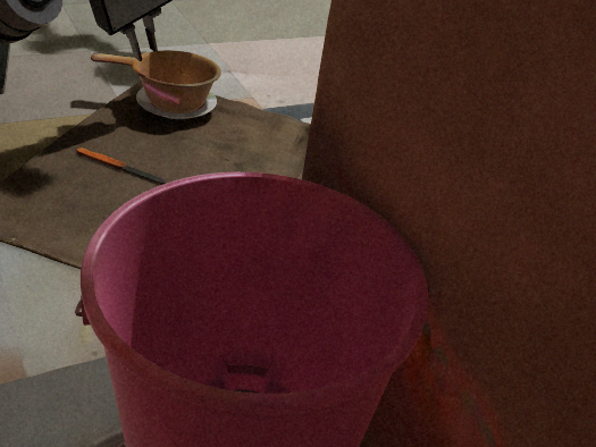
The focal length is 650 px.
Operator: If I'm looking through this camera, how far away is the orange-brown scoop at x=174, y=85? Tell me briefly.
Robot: From the lens, the orange-brown scoop at x=174, y=85 is about 52.6 inches away.
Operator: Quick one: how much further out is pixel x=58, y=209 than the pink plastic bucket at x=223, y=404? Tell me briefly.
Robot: The depth of pixel x=58, y=209 exceeds that of the pink plastic bucket at x=223, y=404 by 26.6 inches.
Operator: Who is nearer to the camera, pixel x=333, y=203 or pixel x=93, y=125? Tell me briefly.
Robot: Of pixel x=333, y=203 and pixel x=93, y=125, the lower depth value goes to pixel x=333, y=203.
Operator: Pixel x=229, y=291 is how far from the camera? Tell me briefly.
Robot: The depth of pixel x=229, y=291 is 30.5 inches.
